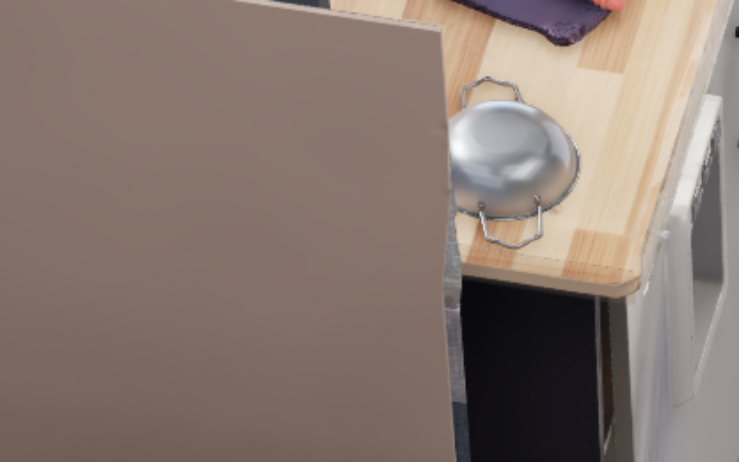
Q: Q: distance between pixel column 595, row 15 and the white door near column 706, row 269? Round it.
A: ~0.3 metres
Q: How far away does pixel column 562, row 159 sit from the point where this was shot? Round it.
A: It's roughly 4.5 metres from the lens.
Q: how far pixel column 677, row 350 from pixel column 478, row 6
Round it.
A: Approximately 0.3 metres.
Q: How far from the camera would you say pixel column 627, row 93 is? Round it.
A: Estimated at 4.5 metres.
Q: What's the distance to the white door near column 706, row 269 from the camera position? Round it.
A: That's 4.8 metres.
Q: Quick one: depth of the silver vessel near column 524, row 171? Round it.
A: Estimated at 4.5 metres.
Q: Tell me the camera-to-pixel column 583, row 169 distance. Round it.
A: 4.5 metres or so.
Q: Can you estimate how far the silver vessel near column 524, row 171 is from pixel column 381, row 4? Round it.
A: 0.2 metres
